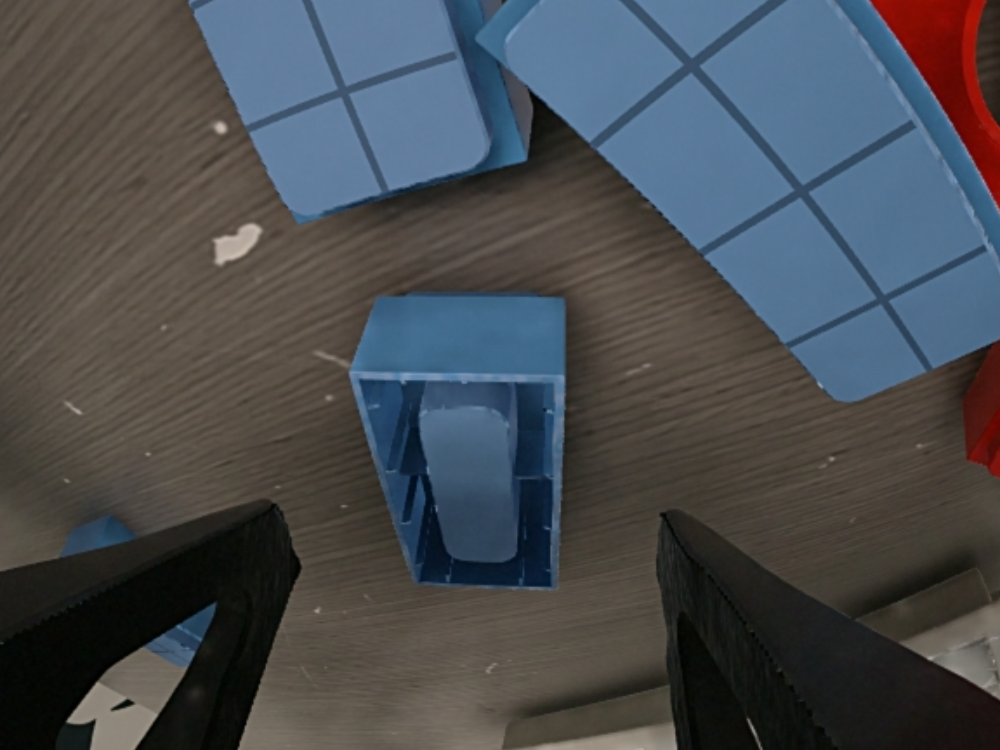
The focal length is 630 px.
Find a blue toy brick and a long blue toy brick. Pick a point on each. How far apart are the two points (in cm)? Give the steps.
Blue toy brick: pixel (434, 400), depth ≈ 9.8 cm
Long blue toy brick: pixel (330, 11), depth ≈ 5.4 cm
Offset in the image plane ≈ 4.1 cm
Depth offset = 9.8 − 5.4 = 4.4 cm
Total distance = √(offset in the image plane² + depth offset²) = √(4.1² + 4.4²) = 6.0 cm
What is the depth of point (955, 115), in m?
0.072
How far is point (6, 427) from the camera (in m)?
0.139
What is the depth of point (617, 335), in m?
0.115
